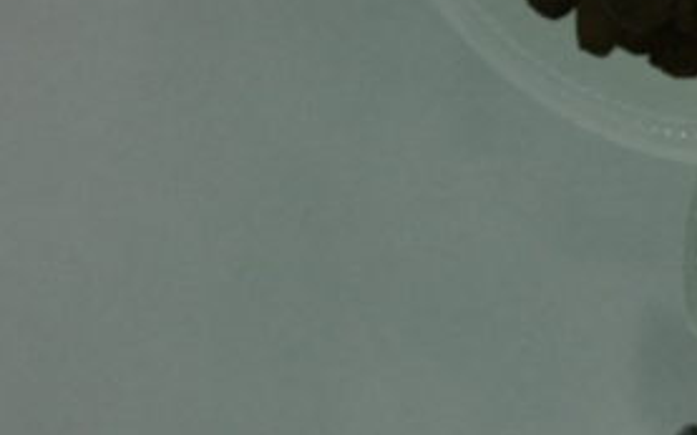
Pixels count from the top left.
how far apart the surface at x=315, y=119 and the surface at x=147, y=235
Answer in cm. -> 5 cm
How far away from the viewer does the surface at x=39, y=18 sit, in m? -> 0.30 m
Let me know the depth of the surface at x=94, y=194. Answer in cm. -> 30 cm
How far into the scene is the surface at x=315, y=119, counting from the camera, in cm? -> 27 cm
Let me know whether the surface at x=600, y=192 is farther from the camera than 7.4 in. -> yes
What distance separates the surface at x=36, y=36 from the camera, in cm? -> 30 cm
